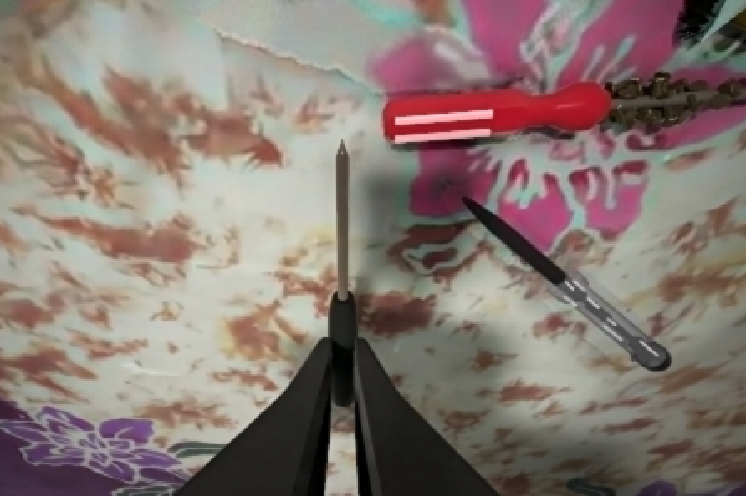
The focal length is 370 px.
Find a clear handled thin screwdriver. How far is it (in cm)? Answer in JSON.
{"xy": [624, 329], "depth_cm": 15.1}
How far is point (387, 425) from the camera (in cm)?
6.4
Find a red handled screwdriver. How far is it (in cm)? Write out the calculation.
Position in the image: (445, 122)
Opposite edges: (580, 81), (584, 130)
Apparent size = √((584 - 580)² + (130 - 81)²) = 49 px
Real size ≈ 1.3 cm
Distance = focal length · real size / apparent size = 370 · 1.3 / 49 = 9.8 cm
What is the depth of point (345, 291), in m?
0.098
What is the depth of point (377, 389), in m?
0.077
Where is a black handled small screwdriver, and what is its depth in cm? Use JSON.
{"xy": [348, 323], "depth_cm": 10.2}
